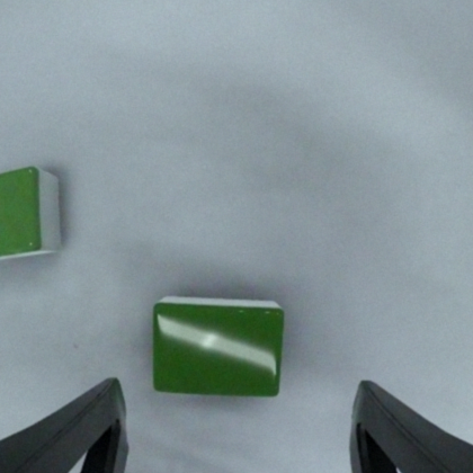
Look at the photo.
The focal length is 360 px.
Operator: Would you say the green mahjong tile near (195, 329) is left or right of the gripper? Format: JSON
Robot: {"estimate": "left"}
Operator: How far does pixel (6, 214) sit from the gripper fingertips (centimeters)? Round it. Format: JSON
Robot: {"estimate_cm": 12}
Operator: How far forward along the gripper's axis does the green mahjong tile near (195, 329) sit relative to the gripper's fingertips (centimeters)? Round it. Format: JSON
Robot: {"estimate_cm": 4}
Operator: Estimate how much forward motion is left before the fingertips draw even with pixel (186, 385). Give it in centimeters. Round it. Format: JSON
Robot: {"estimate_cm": 3}
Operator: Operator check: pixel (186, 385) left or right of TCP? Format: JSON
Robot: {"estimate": "left"}
